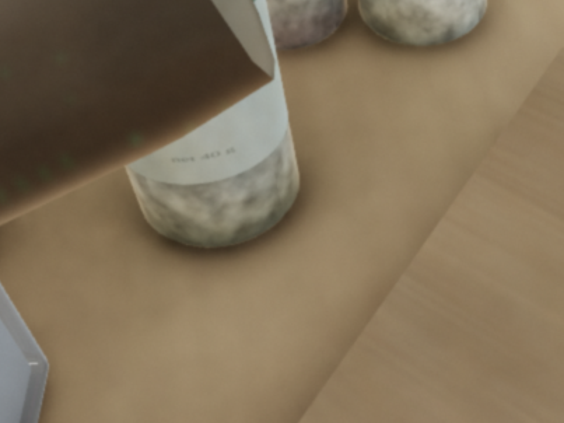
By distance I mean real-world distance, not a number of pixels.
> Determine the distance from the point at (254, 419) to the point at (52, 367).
0.058 meters
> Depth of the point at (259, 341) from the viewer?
0.248 meters
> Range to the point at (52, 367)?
0.252 meters
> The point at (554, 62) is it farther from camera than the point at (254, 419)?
Yes
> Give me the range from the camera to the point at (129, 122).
0.087 meters
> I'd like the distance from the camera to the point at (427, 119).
0.303 meters
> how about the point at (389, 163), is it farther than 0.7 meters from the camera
No
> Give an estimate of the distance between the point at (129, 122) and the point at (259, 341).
0.166 meters
